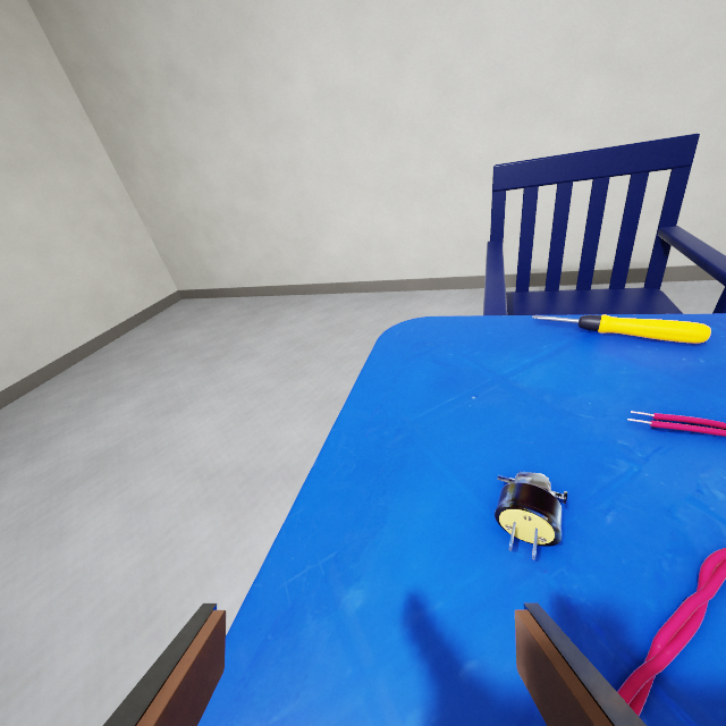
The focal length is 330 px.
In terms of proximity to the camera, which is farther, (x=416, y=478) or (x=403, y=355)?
(x=403, y=355)

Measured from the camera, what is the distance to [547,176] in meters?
1.024

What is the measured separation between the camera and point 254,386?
1.755 metres

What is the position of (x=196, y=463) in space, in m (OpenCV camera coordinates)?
(-0.692, 0.418, 1.363)

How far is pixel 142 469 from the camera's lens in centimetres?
139.0

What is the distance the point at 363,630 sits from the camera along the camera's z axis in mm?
191

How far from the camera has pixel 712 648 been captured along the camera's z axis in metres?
0.161

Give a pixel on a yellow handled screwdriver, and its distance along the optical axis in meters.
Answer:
(692, 334), 0.331 meters

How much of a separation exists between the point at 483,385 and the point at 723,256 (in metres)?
0.884

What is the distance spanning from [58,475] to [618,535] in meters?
1.989

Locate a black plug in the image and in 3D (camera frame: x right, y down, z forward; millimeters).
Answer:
[528, 494], at (103, 82, 204)

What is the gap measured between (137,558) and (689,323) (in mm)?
1454

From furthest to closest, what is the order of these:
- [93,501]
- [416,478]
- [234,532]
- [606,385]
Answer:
[93,501]
[234,532]
[606,385]
[416,478]

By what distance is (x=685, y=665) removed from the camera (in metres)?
0.158

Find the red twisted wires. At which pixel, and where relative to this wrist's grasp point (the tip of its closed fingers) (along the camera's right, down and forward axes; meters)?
[670, 638], offset (0.151, 0.066, 0.079)

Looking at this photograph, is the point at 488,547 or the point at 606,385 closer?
the point at 488,547

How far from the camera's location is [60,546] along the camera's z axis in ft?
3.769

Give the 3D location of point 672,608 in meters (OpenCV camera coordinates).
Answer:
(0.166, 0.132, 0.176)

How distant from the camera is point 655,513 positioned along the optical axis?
0.707ft

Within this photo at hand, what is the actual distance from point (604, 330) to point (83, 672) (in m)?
1.366
